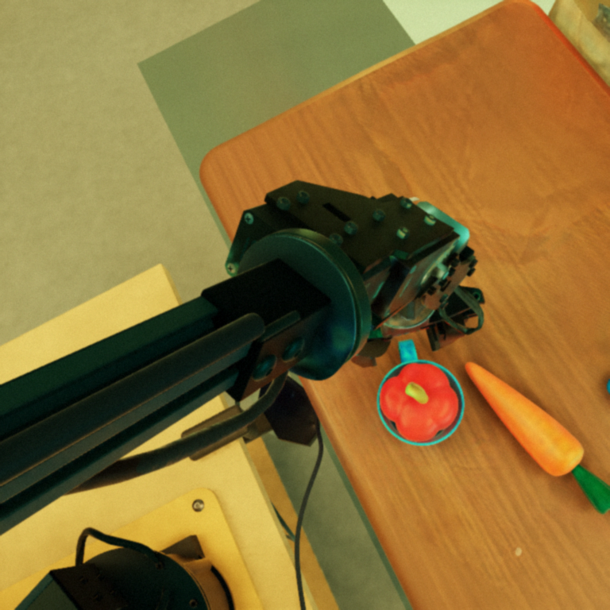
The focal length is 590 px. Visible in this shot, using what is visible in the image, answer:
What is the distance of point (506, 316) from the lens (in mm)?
434

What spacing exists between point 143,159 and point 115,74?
0.271 meters

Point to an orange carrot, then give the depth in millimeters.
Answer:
(546, 453), 377 millimeters

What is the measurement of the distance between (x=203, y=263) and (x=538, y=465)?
0.971 metres

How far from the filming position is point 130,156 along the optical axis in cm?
138.9

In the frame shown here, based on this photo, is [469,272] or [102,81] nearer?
[469,272]

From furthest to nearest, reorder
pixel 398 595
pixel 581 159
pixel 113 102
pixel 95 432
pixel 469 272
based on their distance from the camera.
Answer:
pixel 113 102 → pixel 398 595 → pixel 581 159 → pixel 469 272 → pixel 95 432

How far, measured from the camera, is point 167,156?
137.4 cm

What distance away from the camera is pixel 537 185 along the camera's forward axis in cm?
46.3

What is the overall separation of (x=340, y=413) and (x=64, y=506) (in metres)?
0.221

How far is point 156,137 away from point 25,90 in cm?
40.7

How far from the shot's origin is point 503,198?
0.464m

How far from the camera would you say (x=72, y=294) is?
1.295 metres

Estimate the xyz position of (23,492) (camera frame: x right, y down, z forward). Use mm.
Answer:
(-57, 38, 120)

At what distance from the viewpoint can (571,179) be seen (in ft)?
1.510

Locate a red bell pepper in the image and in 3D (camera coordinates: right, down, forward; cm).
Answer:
(415, 399), at (6.9, 5.9, 36.8)

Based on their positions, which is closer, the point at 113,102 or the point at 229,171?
the point at 229,171

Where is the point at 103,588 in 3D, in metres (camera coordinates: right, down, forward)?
(-0.109, 0.154, 0.321)

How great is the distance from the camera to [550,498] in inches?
15.42
